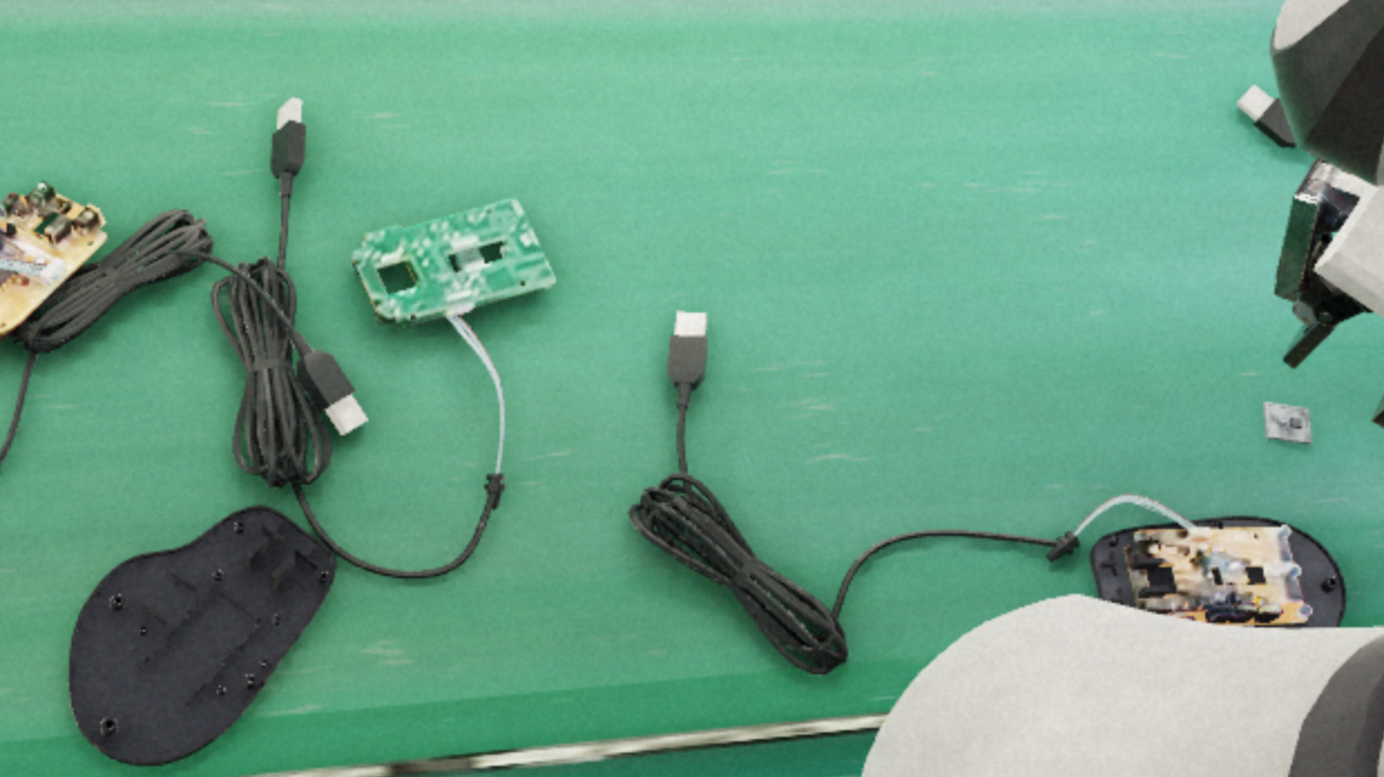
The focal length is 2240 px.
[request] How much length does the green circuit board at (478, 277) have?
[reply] 7.6 centimeters.
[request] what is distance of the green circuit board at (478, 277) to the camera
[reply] 91.6 centimeters.
